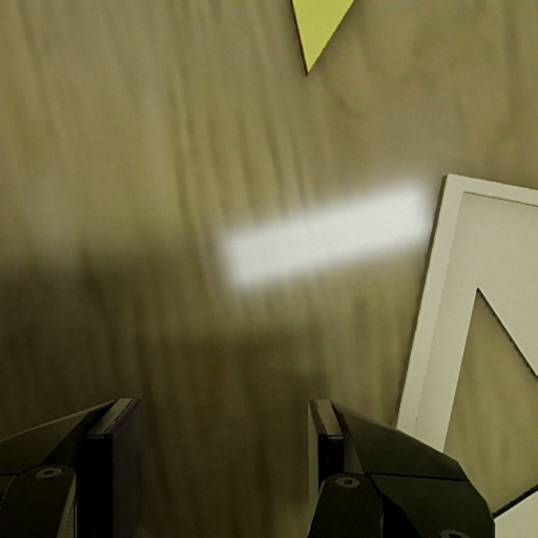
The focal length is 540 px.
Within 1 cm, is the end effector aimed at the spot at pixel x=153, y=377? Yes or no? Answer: no
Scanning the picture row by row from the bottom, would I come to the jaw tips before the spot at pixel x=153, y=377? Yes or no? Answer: yes
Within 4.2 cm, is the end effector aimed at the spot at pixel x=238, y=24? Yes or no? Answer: no
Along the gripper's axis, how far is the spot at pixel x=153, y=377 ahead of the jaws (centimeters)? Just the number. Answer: 3.0
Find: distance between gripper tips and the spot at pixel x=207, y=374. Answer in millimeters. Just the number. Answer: 32
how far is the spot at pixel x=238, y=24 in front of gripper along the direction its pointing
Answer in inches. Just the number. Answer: 1.2
